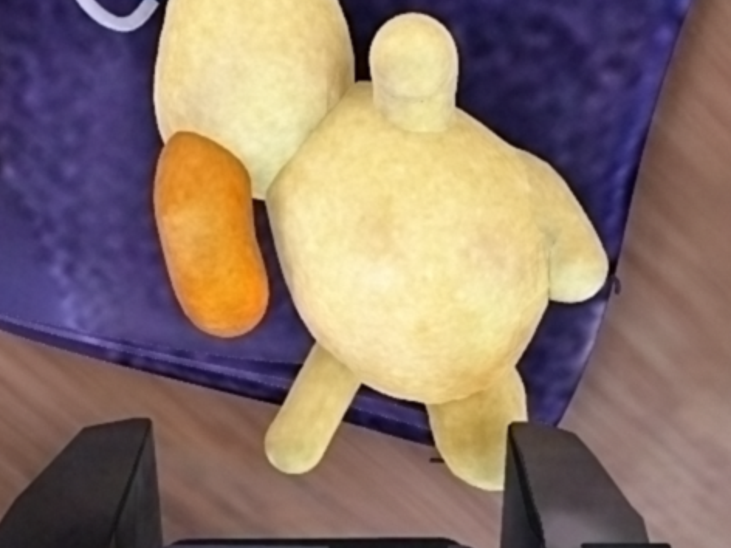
Q1. Measure the point at x=265, y=51 to the point at x=383, y=305, straight line. [millimetres] Just the number.
A1. 37

Q2. Ranking the point at x=567, y=270 and the point at x=41, y=462 by distance from the camera, which comes out farther?
A2. point at x=41, y=462

Q3. Now find how far the point at x=425, y=545 is from the point at x=265, y=10. [millimetres] Just the number.
A3. 84

Q4. Looking at this photo, is the point at x=358, y=273 or the point at x=425, y=545 farther from where the picture was taken?
A4. point at x=358, y=273

Q5. Can you estimate how far the point at x=358, y=273 is from the point at x=41, y=462, in millimetres? Just the number.
A5. 97

Q6. does the point at x=383, y=305 exceed 390 mm in distance from the camera
True or false?
A6. False

Q7. What's the camera depth reading for the point at x=265, y=51, in millimetres? Just the number.
A7. 158

Q8. What's the z-distance of the point at x=265, y=10 from the camera, in millimetres? Just the number.
A8. 158

